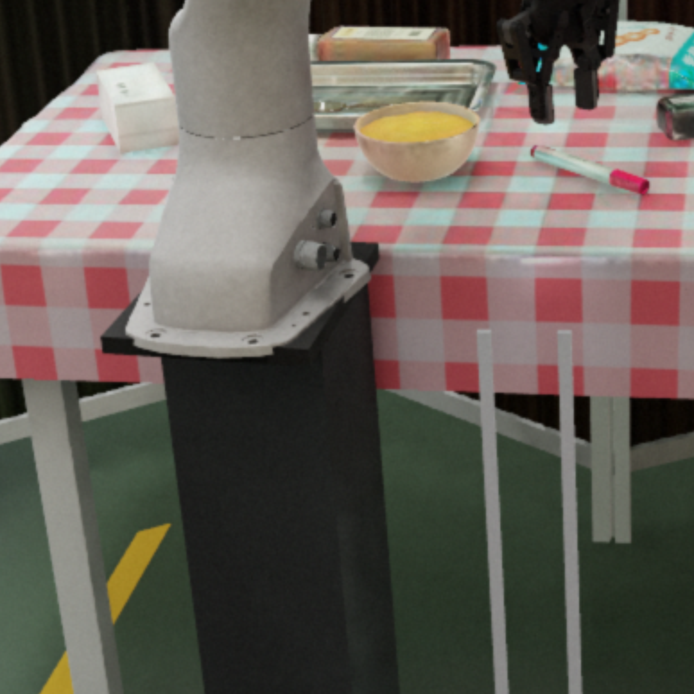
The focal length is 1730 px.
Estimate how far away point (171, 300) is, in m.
1.335
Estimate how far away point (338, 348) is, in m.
1.430
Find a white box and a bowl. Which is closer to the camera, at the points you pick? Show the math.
White box: at (126, 92), depth: about 179.1 cm
Bowl: at (422, 155), depth: about 160.0 cm
Comparison: 160.0 < 179.1
Answer: bowl
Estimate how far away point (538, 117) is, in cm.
158.4
